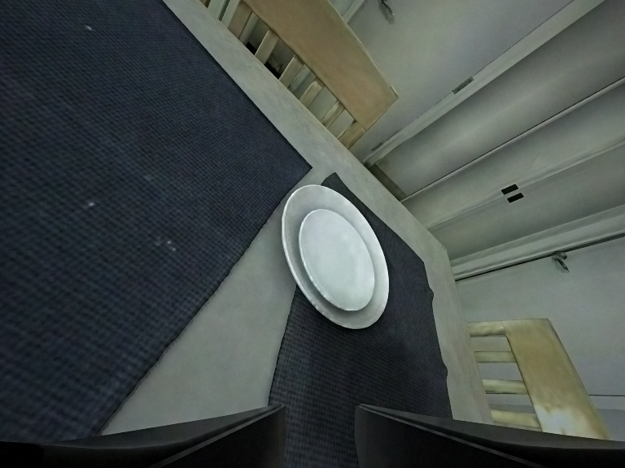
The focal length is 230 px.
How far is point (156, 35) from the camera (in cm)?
27.5
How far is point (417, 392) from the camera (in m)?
0.328
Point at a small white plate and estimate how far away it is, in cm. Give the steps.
Position in the image: (347, 275)
Edges: (312, 211), (361, 308)
Span in the image = √((361 - 312)² + (308 - 211)²) = 109 px
Physical span ≈ 13.7 cm
Distance from the camera = focal length × physical span / span in the image = 230 × 13.7 / 109 = 28.9 cm
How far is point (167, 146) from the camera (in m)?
0.224
